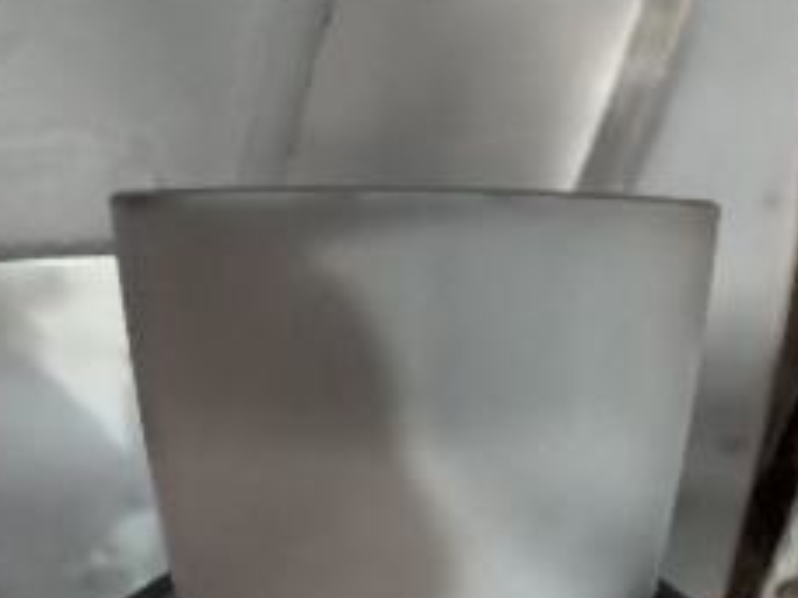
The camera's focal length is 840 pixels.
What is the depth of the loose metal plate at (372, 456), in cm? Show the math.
Physical span: about 6.2 cm
Edges: (161, 522), (671, 522)
Span in the image = 671 - 161 = 510 px
Depth = focal length * physical span / span in the image = 840 * 6.2 / 510 = 10.2 cm
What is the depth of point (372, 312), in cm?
8.6
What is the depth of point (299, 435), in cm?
9.3
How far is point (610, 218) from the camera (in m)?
0.080
